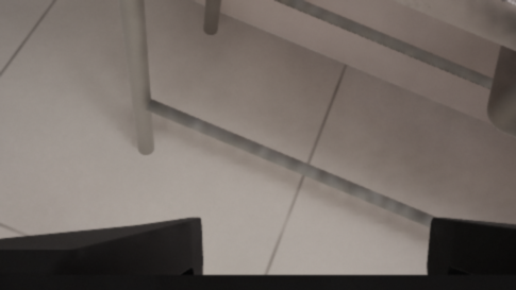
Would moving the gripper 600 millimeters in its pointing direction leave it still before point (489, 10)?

no

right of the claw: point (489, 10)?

yes

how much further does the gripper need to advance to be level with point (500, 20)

320 millimeters

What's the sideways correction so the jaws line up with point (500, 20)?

right: 166 millimeters

